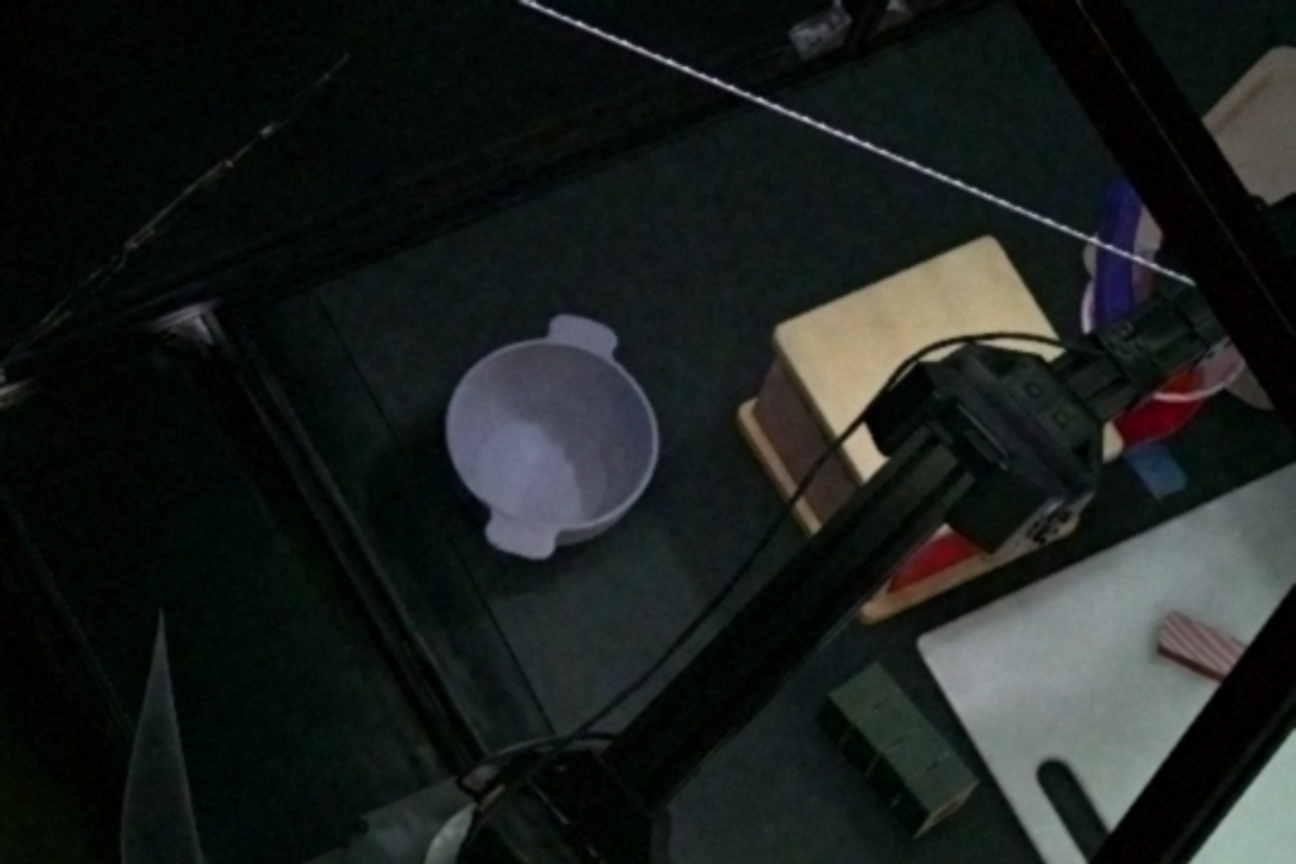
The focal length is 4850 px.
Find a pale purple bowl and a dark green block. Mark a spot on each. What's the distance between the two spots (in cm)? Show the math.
Pale purple bowl: pixel (537, 429), depth ≈ 275.2 cm
Dark green block: pixel (904, 762), depth ≈ 266.3 cm
Offset across the image ≈ 27.4 cm
Depth offset = 275.2 − 266.3 = 8.9 cm
Total distance = √(offset across the image² + depth offset²) = √(27.4² + 8.9²) = 28.8 cm
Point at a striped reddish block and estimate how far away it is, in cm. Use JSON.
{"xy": [1194, 636], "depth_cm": 275.0}
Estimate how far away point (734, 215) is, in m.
2.837
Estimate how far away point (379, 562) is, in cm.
268.3
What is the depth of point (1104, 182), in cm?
289.0
